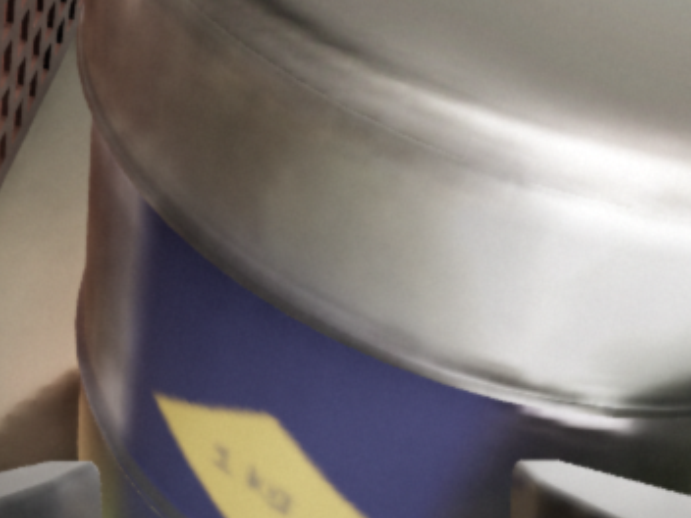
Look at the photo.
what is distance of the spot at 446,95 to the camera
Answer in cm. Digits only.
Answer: 16.1
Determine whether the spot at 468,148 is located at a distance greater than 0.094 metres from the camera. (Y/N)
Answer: Y
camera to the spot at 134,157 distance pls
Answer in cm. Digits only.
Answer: 20.3
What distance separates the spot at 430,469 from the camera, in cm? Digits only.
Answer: 20.5
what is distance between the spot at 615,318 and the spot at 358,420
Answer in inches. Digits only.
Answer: 2.2
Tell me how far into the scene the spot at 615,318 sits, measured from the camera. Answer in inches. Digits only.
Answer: 6.7
